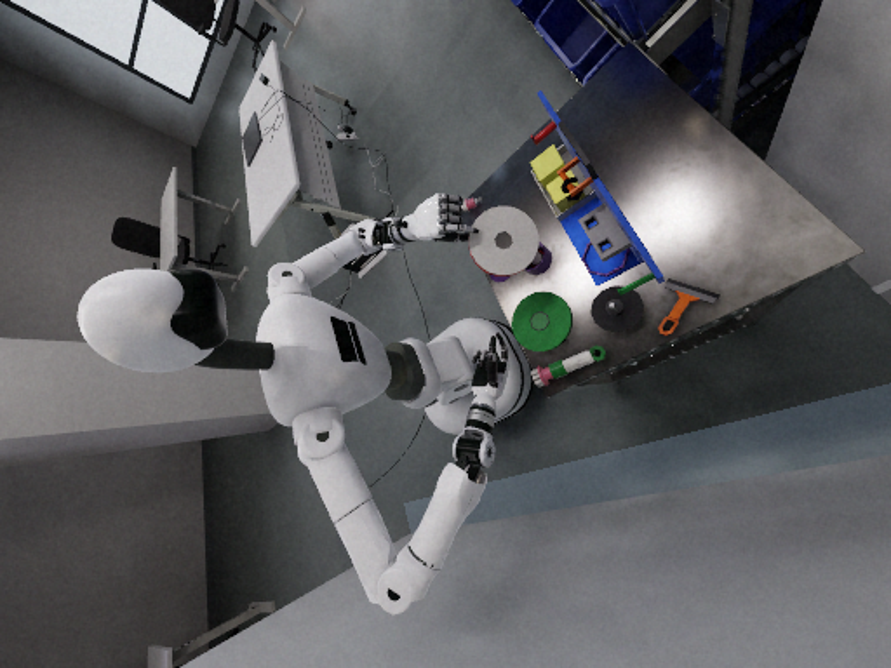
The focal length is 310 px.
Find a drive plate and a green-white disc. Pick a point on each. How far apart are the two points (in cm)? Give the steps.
Drive plate: at (623, 307), depth: about 59.9 cm
Green-white disc: at (531, 338), depth: about 72.3 cm
Offset across the image: about 15.7 cm
Depth offset = 72.3 - 59.9 = 12.4 cm
Straight-line distance = sqrt(offset across the image^2 + depth offset^2) = sqrt(15.7^2 + 12.4^2) = 20.0 cm
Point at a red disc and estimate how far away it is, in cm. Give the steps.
Pixel: (522, 233)
Opposite edges: (468, 241), (539, 241)
Apparent size = 539 - 468 = 71 px
Real size: about 14.1 cm
Depth = focal length * real size / apparent size = 310 * 14.1 / 71 = 61.6 cm
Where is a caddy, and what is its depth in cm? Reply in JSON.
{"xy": [596, 211], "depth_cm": 56.0}
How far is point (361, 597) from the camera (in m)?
1.102
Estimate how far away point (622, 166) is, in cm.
65.4
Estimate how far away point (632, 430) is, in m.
1.226
